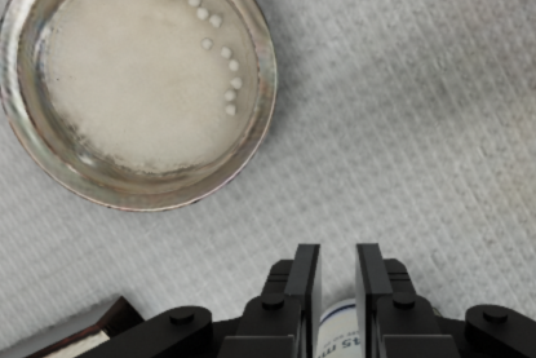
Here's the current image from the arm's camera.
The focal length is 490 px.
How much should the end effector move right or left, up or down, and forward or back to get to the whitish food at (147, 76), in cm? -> 9.8 cm to the left, 5.8 cm up, 12.0 cm forward
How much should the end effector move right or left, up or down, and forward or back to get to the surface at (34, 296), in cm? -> 18.3 cm to the left, 7.3 cm down, 14.0 cm forward
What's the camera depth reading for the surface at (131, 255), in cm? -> roughly 29.4 cm
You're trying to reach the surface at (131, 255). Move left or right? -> left
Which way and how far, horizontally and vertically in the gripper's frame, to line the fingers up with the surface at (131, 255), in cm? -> 12.3 cm to the left, 4.7 cm down
